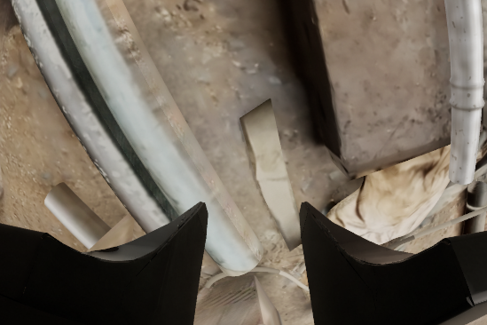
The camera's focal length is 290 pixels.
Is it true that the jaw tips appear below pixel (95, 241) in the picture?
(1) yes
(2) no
2
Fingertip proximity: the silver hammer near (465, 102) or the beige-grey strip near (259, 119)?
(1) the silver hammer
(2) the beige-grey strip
2
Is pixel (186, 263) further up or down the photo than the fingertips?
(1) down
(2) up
1
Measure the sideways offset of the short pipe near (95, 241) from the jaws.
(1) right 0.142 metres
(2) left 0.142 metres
2
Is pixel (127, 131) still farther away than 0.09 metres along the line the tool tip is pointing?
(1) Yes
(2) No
2
